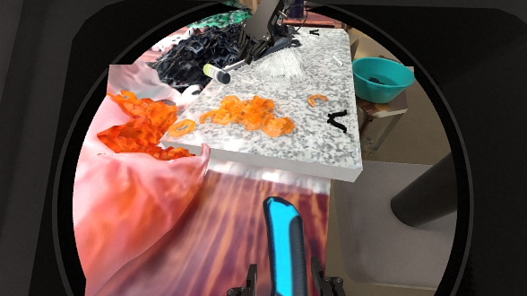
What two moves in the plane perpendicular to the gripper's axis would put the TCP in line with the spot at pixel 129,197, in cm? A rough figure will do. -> 16 left, 7 up
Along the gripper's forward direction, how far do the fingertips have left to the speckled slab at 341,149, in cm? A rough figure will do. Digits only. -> 7
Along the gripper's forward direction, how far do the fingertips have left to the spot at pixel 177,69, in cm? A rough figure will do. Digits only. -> 24
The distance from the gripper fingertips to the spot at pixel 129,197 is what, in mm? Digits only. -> 175
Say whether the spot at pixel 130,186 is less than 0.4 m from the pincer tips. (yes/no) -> yes
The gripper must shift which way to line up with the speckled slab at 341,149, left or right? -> right
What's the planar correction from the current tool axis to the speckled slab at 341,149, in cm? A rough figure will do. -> 9 right, 12 up
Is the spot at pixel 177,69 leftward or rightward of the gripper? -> left
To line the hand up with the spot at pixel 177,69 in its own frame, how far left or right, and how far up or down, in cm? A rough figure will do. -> 23 left, 29 up
